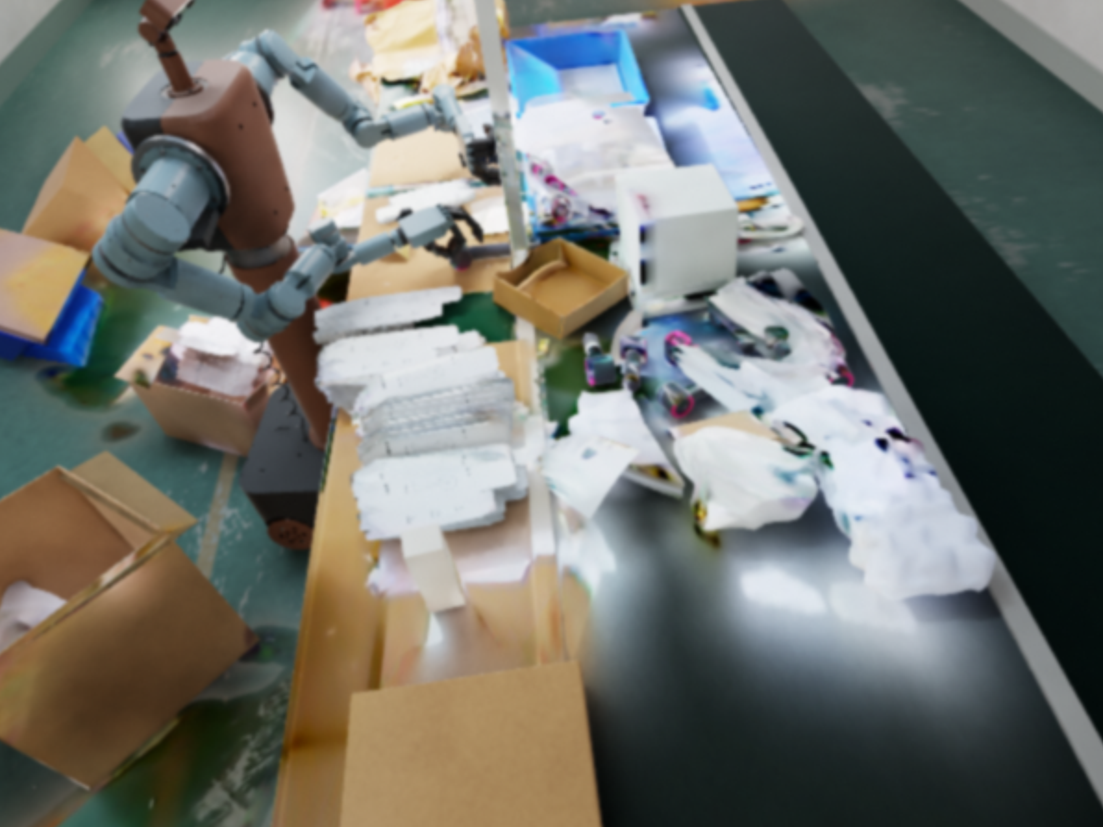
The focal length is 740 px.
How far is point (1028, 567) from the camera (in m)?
1.239
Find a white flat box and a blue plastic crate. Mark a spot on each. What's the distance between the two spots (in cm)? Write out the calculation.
White flat box: pixel (374, 309), depth ≈ 173.6 cm
Blue plastic crate: pixel (65, 343), depth ≈ 286.2 cm
Difference across the image ≈ 155.5 cm
Depth difference = 286.2 − 173.6 = 112.6 cm
Straight-line distance = √(difference across the image² + depth difference²) = √(155.5² + 112.6²) = 192.0 cm
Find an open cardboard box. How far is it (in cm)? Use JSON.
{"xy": [110, 687], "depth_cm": 173.8}
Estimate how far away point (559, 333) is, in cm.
166.4
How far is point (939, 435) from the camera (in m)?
1.434
